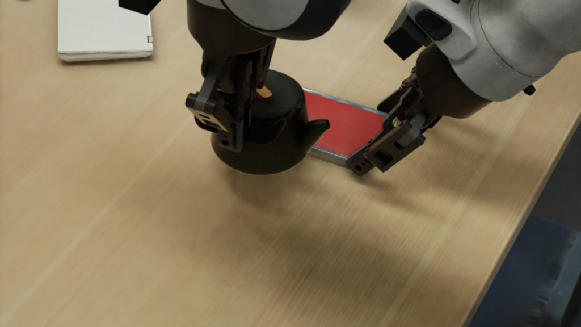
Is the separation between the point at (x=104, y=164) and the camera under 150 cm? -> yes
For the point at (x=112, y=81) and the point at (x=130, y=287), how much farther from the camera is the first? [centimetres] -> Estimated 20.1 cm.
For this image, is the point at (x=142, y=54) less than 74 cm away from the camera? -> no
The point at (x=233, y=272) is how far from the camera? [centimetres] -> 101.9 cm.
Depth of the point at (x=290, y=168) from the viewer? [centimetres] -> 106.4 cm or so.
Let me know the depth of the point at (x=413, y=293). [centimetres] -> 100.7 cm or so.
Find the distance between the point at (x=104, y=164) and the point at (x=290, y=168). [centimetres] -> That's roughly 18.6 cm.
